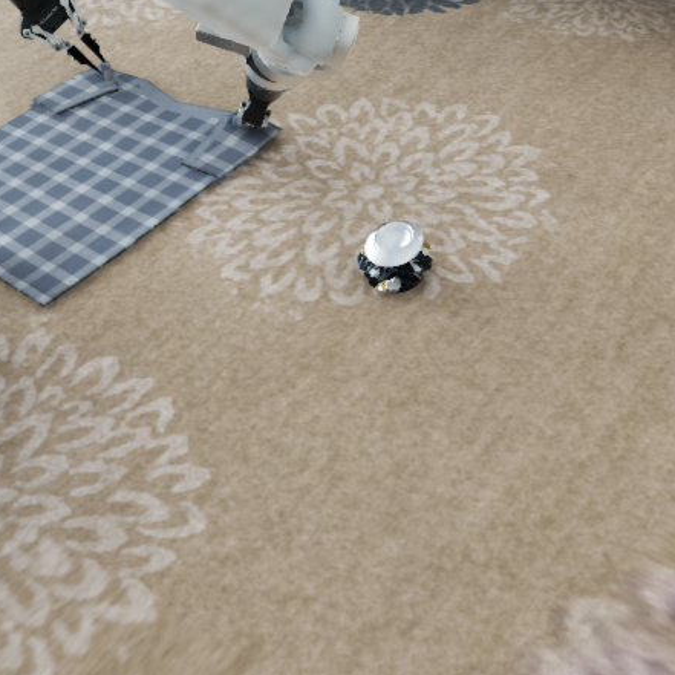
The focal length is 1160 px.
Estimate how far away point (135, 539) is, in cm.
98.9
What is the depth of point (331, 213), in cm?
133.7
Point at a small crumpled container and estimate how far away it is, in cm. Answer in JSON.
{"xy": [395, 260], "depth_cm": 119.3}
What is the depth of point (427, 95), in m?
1.53
